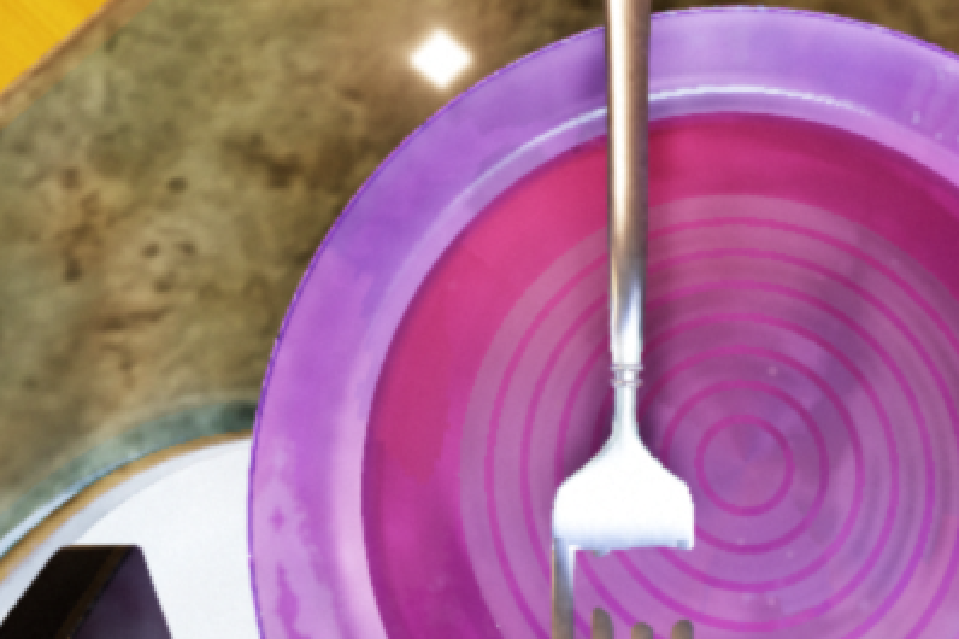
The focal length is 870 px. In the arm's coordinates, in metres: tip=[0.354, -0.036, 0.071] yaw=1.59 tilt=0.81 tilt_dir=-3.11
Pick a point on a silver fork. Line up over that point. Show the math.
Silver fork: pixel (627, 505)
Going straight down, the gripper lands at: (603, 499)
Offset right in the picture ≈ 0.004 m
Offset up in the picture ≈ -0.001 m
Picture right, in the arm's axes = (cos(yaw), sin(yaw)) = (cos(1.59), sin(1.59)) = (-0.019, 1.000)
Picture up, in the arm's axes = (-sin(yaw), cos(yaw)) = (-1.000, -0.019)
Move = offset right × picture right + offset up × picture up = 0.004 × (-0.019, 1.000) + (-0.001) × (-1.000, -0.019) = (0.001, 0.004) m
New position = tip + move = (0.354, -0.036) + (0.001, 0.004) = (0.355, -0.032) m
Length of the move = √(0.001² + 0.004²) = 0.004 m
Lined up to begin with (within 0.02 m)? 0.004 < 0.02, so yes
